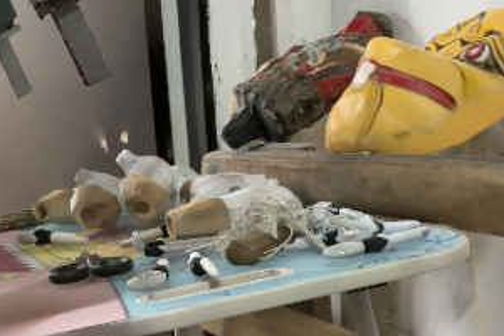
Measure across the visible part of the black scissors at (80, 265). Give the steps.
True span ≈ 6.1 cm
Opposite edges: (48, 271), (130, 257)
Span in pixels = √((130 - 48)² + (271 - 257)²) = 83 px
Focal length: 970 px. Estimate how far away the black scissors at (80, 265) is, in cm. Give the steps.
Distance = focal length · true span / span in pixels = 970 · 6.1 / 83 = 71.3 cm
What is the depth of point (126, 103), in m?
1.334
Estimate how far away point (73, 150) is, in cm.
148.2
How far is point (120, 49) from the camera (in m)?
1.337
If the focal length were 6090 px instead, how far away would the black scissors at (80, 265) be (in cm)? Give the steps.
Distance = focal length · true span / span in pixels = 6090 · 6.1 / 83 = 447.6 cm
